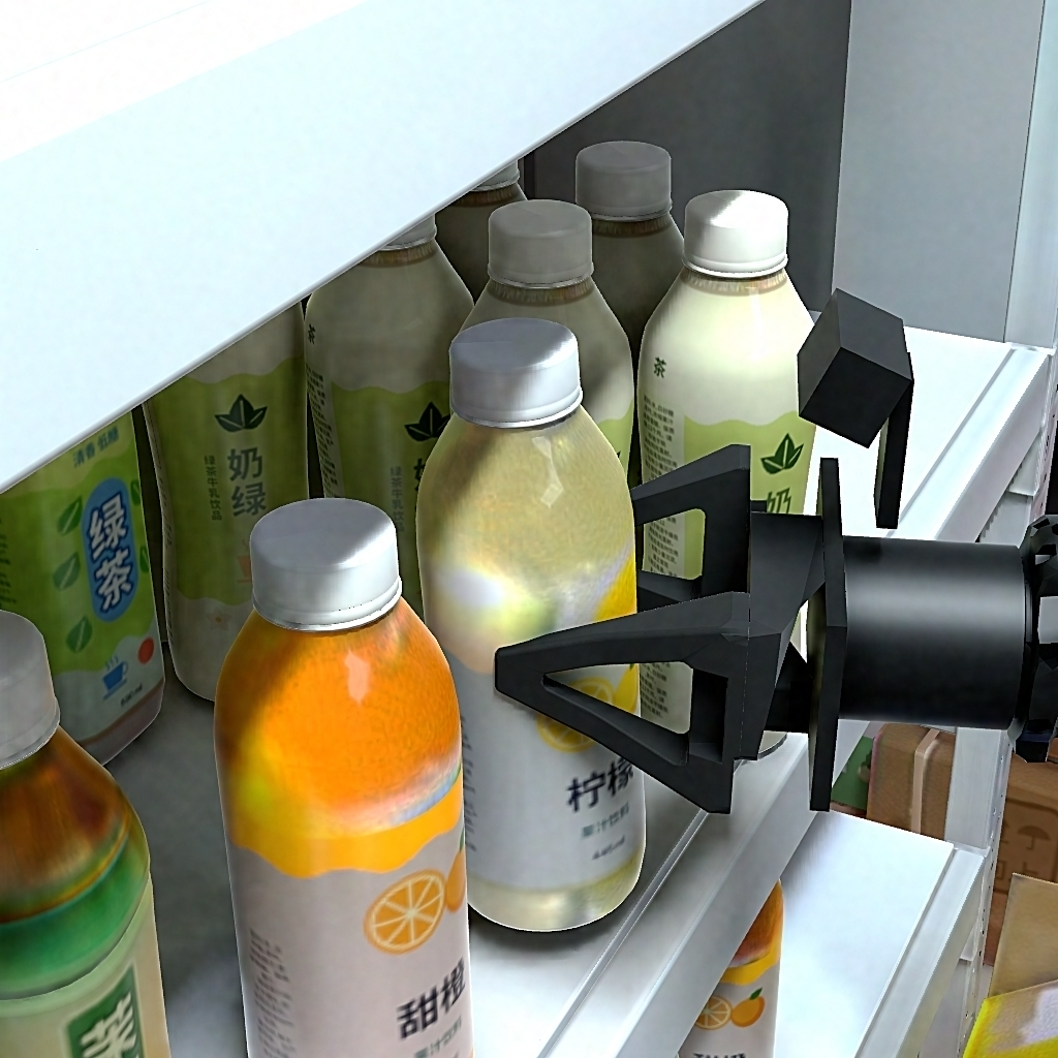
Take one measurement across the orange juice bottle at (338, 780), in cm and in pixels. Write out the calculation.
Physical size ≈ 6.5 cm
Edges: (219, 785), (462, 775)
Size in the image = √((462 - 219)² + (785 - 775)²) = 243 px
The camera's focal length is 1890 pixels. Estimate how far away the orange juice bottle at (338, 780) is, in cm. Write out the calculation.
Depth = focal length · physical size / size in the image = 1890 · 6.5 / 243 = 50.6 cm
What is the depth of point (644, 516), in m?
0.613
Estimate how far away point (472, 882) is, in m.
0.619
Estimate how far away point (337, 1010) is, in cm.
52.2
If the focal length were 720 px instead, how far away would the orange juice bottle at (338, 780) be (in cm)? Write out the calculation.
Depth = focal length · physical size / size in the image = 720 · 6.5 / 243 = 19.3 cm
